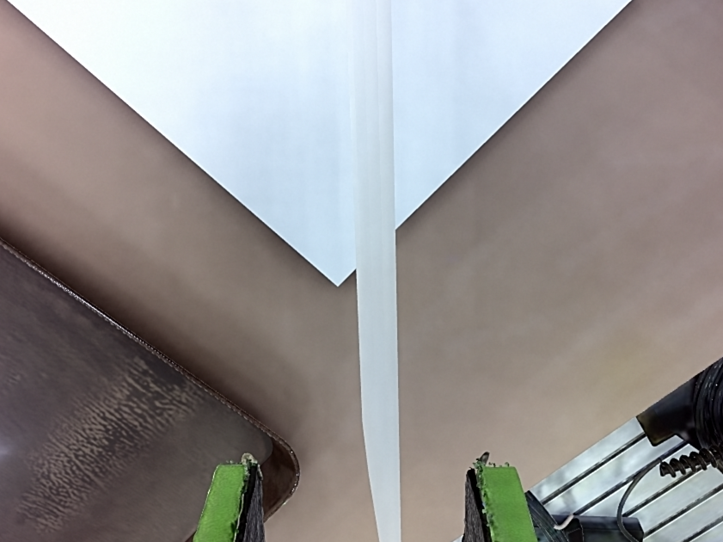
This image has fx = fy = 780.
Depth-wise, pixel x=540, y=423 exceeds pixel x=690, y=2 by 93 millimetres.
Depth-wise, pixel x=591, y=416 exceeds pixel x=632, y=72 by 77 millimetres.
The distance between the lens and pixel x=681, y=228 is 423 millimetres.
